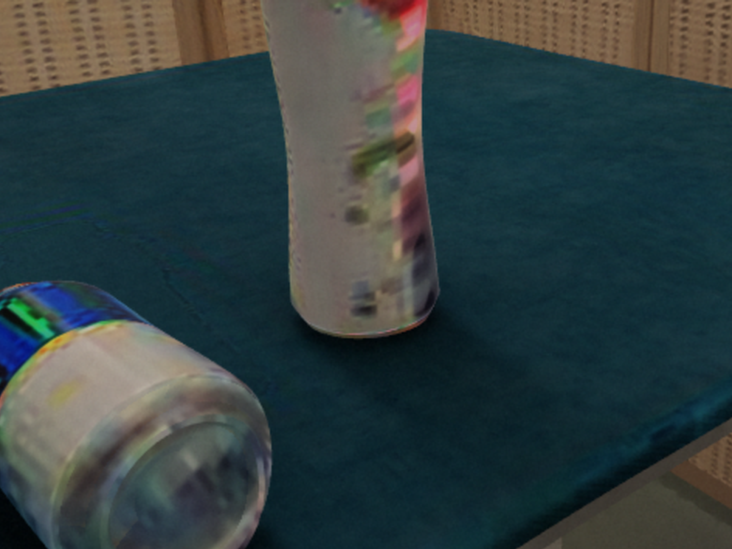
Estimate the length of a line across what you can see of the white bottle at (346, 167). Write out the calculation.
Actual size ≈ 5.6 cm
Edges: (287, 170), (423, 164)
Size in pixels = √((423 - 287)² + (170 - 164)²) = 136 px
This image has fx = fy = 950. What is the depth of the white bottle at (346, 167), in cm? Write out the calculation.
Depth = focal length × actual size / size in pixels = 950 × 5.6 / 136 = 39.1 cm
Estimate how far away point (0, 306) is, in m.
0.30
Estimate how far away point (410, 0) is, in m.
0.36
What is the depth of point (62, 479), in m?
0.24
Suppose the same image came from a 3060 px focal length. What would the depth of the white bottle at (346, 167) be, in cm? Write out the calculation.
Depth = focal length × actual size / size in pixels = 3060 × 5.6 / 136 = 126.0 cm
